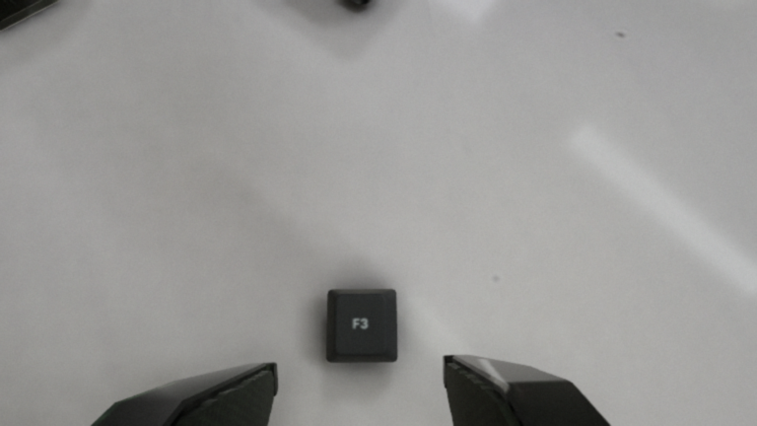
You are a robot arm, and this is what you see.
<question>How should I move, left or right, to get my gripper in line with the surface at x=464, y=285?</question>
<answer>I'm going with right.</answer>
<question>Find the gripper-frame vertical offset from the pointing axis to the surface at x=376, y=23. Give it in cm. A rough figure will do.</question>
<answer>It's 9 cm up in the gripper's frame.</answer>
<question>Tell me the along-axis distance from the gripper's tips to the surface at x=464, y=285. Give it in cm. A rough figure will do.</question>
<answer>Approx. 4 cm.</answer>
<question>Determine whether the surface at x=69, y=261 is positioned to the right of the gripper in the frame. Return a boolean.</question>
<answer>false</answer>
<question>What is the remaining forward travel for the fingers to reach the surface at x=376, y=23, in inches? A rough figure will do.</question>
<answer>Roughly 3 in ahead of the tips.</answer>
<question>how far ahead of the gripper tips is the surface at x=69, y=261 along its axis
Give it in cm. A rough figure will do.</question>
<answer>4 cm along the approach axis.</answer>
